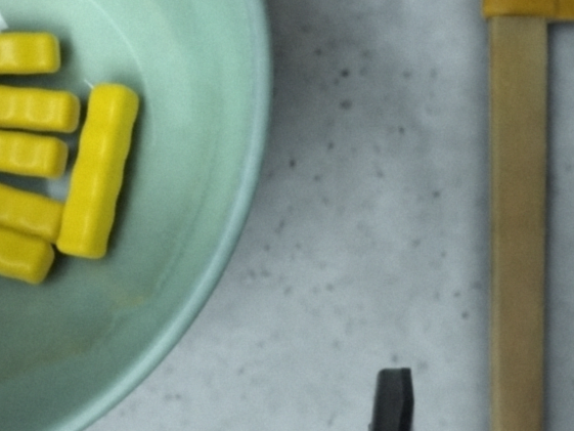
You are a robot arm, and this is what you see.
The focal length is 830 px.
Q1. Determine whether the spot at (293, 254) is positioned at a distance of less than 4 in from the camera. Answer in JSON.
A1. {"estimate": false}

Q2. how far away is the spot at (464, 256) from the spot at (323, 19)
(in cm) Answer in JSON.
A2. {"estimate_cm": 8}

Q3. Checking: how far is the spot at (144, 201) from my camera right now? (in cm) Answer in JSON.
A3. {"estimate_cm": 25}

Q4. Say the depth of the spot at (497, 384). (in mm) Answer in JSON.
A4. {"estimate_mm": 234}

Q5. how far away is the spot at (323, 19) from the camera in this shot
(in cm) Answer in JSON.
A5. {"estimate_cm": 25}

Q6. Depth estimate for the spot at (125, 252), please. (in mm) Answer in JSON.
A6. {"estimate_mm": 243}

